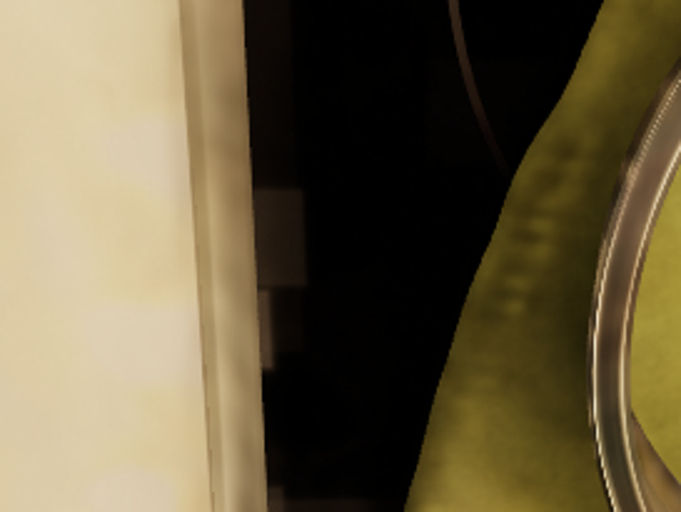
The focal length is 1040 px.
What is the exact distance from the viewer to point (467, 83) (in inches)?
4.71

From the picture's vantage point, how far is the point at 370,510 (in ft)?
0.437

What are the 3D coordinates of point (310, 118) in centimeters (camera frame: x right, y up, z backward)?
(-0.3, 1.5, -12.2)

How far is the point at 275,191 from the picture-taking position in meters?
0.124

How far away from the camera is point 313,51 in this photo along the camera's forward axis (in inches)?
4.72

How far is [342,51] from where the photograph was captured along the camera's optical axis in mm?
120

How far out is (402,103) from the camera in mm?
121

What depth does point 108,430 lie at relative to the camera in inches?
5.38

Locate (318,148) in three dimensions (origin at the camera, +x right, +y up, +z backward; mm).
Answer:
(-2, 12, -122)

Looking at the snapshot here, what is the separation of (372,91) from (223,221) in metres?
0.023

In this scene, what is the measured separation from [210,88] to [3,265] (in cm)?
3.5

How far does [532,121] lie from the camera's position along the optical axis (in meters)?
0.120

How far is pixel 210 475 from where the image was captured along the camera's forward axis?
13.4cm

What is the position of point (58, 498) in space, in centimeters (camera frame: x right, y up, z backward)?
(-3.7, -3.2, -13.9)
